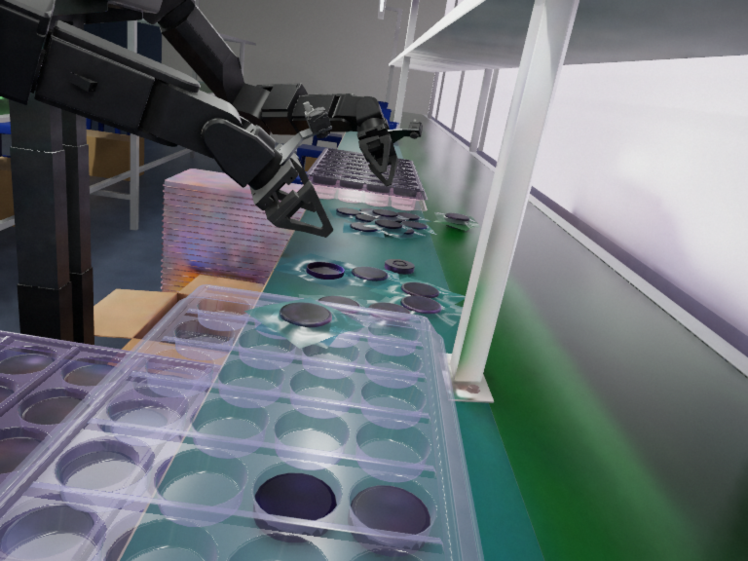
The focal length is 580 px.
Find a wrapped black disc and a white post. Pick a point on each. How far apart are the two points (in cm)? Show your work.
Wrapped black disc: pixel (412, 286), depth: about 94.0 cm
White post: pixel (520, 155), depth: about 59.2 cm
Difference across the image: about 16.4 cm
Depth difference = 94.0 - 59.2 = 34.8 cm
Straight-line distance = sqrt(difference across the image^2 + depth difference^2) = sqrt(16.4^2 + 34.8^2) = 38.5 cm
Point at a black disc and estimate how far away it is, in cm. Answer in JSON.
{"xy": [400, 231], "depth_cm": 125.5}
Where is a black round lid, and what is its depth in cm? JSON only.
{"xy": [289, 318], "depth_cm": 66.8}
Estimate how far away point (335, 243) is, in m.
1.152
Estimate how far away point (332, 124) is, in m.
1.325
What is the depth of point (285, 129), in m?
1.393
